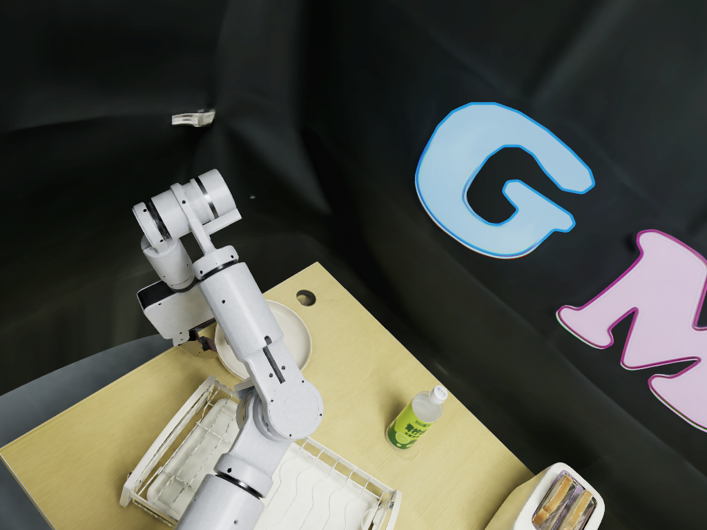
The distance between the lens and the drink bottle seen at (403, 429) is 4.0 ft.
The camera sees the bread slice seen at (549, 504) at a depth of 3.6 ft.
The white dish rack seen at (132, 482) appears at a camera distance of 3.2 ft.
